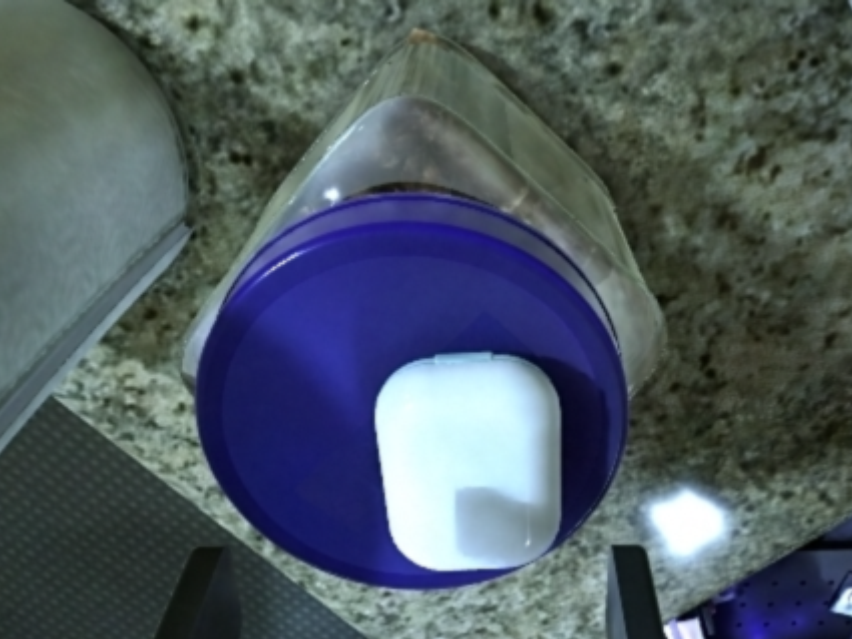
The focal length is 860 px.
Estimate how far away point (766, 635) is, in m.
0.812
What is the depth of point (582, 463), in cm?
23.0
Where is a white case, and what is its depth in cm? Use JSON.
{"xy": [438, 463], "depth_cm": 20.3}
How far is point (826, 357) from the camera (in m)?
0.412
